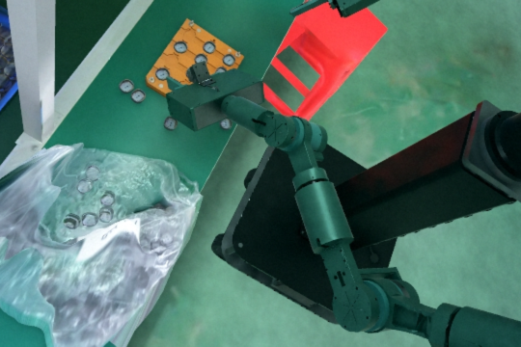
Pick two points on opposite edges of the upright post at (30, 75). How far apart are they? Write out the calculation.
Actual size ≈ 5.1 cm
Edges: (16, 76), (54, 74)
Size in the image = sqrt((54 - 16)^2 + (76 - 74)^2) = 38 px
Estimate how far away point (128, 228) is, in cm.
82.2
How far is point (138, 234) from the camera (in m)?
0.862
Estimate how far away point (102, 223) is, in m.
0.873
